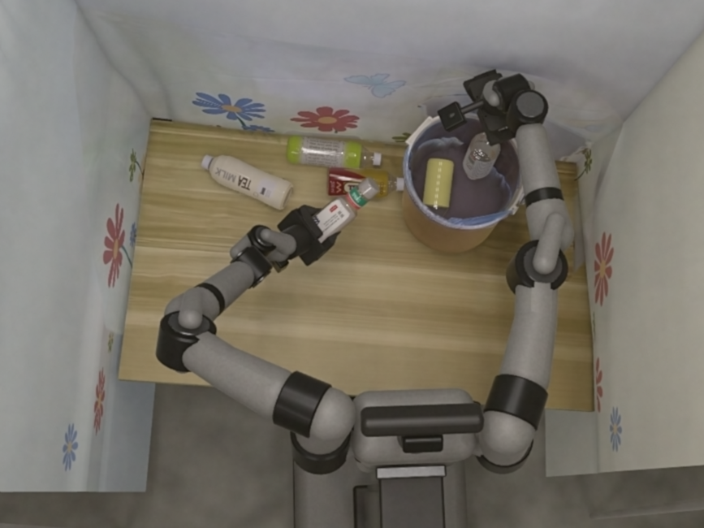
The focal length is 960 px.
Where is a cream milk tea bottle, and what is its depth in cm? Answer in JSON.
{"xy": [240, 179], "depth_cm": 213.6}
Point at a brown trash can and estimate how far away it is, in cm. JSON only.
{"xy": [454, 240], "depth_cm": 207.0}
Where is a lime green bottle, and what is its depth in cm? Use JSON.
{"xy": [325, 148], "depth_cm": 216.5}
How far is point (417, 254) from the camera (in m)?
2.198
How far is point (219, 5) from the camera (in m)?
1.609
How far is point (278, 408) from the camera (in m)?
1.416
